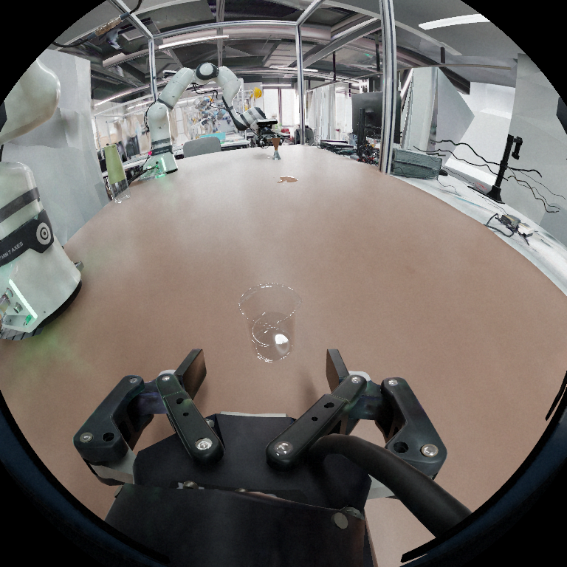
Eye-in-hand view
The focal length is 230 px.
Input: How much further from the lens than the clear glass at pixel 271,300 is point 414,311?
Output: About 3.6 cm
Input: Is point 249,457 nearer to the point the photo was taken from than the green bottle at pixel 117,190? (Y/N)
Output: Y
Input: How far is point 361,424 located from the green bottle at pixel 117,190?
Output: About 98.3 cm
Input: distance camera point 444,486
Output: About 9.6 cm
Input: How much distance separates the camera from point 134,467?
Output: About 5.0 cm
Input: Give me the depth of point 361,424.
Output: About 15.3 cm
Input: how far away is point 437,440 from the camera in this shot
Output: About 5.5 cm
